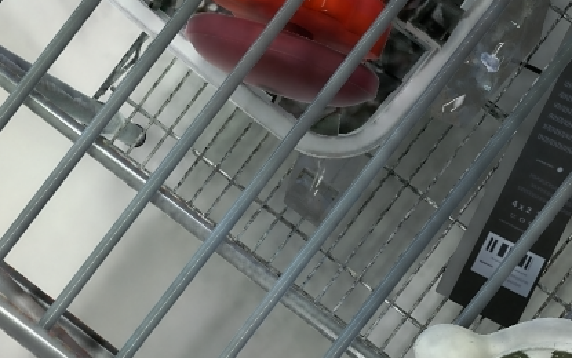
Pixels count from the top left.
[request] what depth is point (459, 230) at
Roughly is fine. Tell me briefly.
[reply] I'd estimate 88 cm.
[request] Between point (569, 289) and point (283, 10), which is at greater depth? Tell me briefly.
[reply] Point (569, 289) is the farther one.
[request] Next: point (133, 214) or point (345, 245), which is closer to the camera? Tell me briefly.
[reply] Pretty sure it's point (133, 214).
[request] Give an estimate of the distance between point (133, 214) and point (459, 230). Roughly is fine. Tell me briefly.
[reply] I get 73 cm.
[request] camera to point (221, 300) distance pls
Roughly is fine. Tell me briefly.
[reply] Approximately 90 cm.
